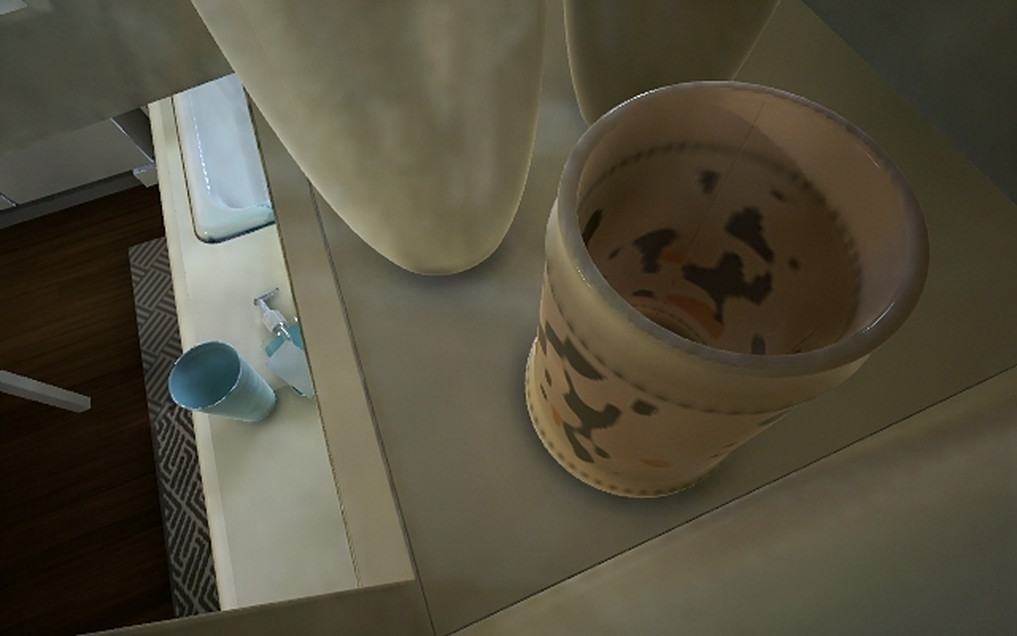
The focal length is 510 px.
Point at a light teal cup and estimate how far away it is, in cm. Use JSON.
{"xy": [224, 372], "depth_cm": 69.4}
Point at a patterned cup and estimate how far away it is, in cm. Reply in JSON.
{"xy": [652, 275], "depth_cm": 18.5}
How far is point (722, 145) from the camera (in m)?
0.125
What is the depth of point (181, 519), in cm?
153.1
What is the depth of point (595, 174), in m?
0.118
